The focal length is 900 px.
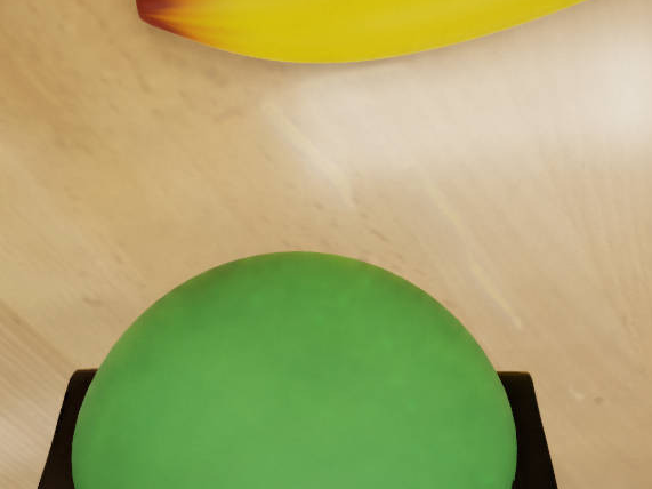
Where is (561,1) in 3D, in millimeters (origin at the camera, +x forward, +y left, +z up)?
(177, -46, 48)

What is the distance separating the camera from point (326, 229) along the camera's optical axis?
0.263 m

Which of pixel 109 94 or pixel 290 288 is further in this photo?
pixel 109 94

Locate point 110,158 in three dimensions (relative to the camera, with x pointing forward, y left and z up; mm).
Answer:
(248, 59, 24)

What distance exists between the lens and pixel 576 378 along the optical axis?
0.304 metres

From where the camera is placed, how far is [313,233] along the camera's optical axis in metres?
0.264

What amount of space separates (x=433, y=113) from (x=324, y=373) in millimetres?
148

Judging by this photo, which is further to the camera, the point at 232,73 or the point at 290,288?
the point at 232,73

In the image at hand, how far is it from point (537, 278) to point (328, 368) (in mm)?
187

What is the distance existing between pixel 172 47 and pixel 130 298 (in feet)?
0.304

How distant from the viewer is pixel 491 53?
0.222 m

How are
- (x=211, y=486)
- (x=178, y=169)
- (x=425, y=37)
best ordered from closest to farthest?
(x=211, y=486) < (x=425, y=37) < (x=178, y=169)

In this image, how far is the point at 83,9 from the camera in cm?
21.8

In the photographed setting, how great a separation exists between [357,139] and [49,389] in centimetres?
15.2

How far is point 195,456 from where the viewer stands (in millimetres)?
95

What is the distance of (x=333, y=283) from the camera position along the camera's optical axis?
0.108m

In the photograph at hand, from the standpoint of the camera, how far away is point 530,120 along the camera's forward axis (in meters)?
0.235

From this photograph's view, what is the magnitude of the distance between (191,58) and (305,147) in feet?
0.127

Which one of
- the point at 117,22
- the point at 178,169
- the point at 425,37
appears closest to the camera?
the point at 425,37

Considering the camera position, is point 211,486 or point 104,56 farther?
point 104,56

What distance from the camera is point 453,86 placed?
22.9cm

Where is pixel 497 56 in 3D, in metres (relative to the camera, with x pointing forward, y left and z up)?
(0.223, -0.042, 0.046)

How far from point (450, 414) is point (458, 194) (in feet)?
0.514
